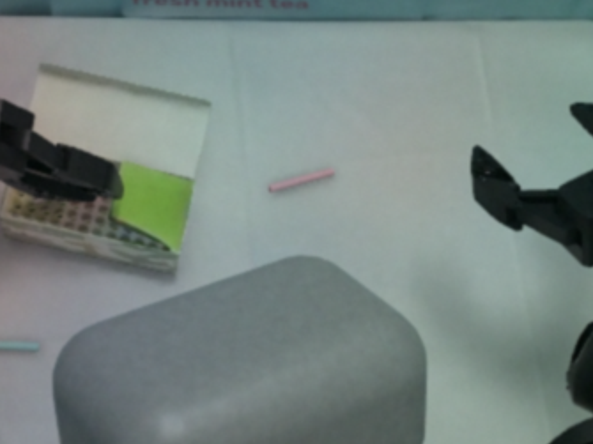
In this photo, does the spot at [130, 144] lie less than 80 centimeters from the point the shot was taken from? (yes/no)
No
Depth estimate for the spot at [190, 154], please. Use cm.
127 centimeters
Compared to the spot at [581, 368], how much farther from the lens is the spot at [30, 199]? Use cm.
36 centimeters
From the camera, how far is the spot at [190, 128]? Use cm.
128 centimeters
